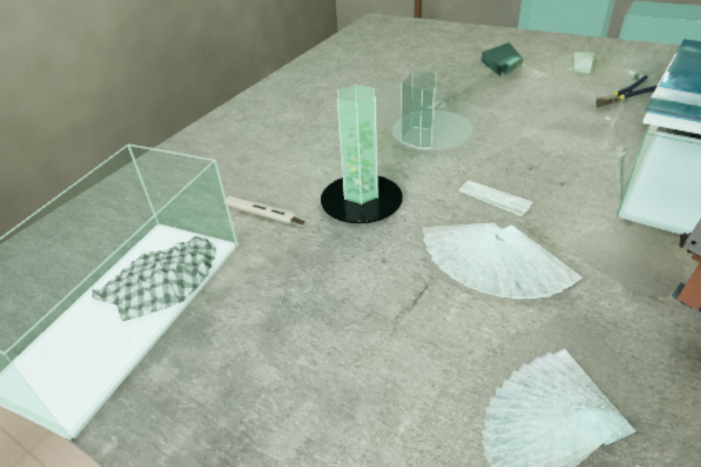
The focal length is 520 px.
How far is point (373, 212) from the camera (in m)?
1.068
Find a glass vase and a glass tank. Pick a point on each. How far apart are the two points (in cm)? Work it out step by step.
Glass vase: at (365, 178), depth ~ 106.1 cm
Glass tank: at (58, 289), depth ~ 90.8 cm
Offset across the image ~ 59.1 cm
Depth offset = 106.1 - 90.8 = 15.3 cm
Total distance = sqrt(offset across the image**2 + depth offset**2) = sqrt(59.1**2 + 15.3**2) = 61.0 cm
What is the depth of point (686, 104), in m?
0.909
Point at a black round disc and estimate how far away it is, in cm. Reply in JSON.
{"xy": [375, 211], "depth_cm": 107.1}
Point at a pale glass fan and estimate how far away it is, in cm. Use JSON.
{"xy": [500, 256], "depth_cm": 92.4}
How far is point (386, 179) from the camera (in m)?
1.157
